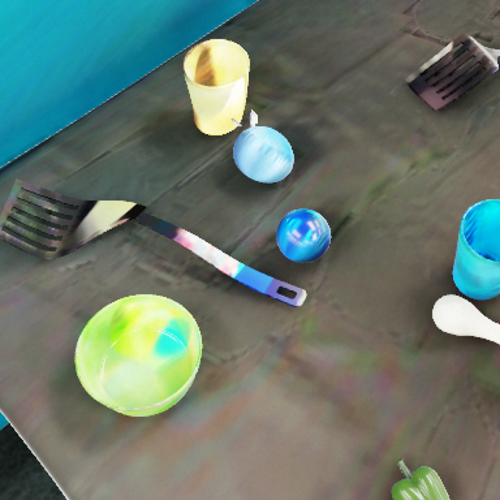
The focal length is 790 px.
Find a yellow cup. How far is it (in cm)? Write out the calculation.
Pixel: (218, 97)
Opposite edges: (210, 40), (231, 131)
Apparent span = √((231 - 210)² + (131 - 40)²) = 93 px
Physical span ≈ 10.5 cm
Depth = focal length · physical span / apparent span = 790 · 10.5 / 93 = 89.2 cm
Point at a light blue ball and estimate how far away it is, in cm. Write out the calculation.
Pixel: (263, 158)
Opposite edges: (240, 135), (287, 175)
Apparent span = √((287 - 240)² + (175 - 135)²) = 62 px
Physical span ≈ 6.7 cm
Depth = focal length · physical span / apparent span = 790 · 6.7 / 62 = 85.4 cm
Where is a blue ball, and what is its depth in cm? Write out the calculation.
Pixel: (307, 233)
Opposite edges: (276, 235), (330, 235)
Apparent span = 330 - 276 = 54 px
Physical span ≈ 5.6 cm
Depth = focal length · physical span / apparent span = 790 · 5.6 / 54 = 81.9 cm
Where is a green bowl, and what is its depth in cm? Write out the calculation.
Pixel: (132, 369)
Opposite edges: (111, 408), (166, 298)
Apparent span = √((166 - 111)² + (408 - 298)²) = 123 px
Physical span ≈ 11.8 cm
Depth = focal length · physical span / apparent span = 790 · 11.8 / 123 = 75.8 cm
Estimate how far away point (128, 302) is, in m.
0.76
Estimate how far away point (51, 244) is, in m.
0.83
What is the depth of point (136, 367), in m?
0.77
